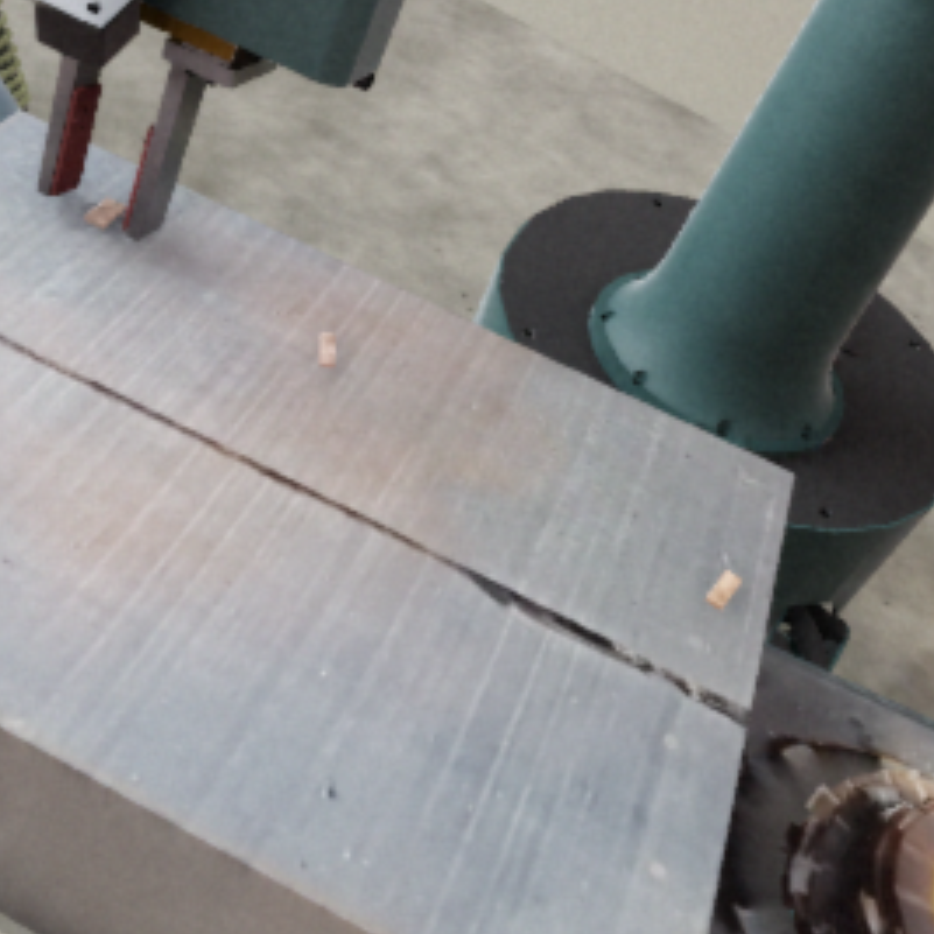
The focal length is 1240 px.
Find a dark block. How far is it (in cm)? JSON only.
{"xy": [477, 669], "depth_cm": 34.5}
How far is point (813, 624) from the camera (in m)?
1.13
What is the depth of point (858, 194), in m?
0.96
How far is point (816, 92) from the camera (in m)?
0.94
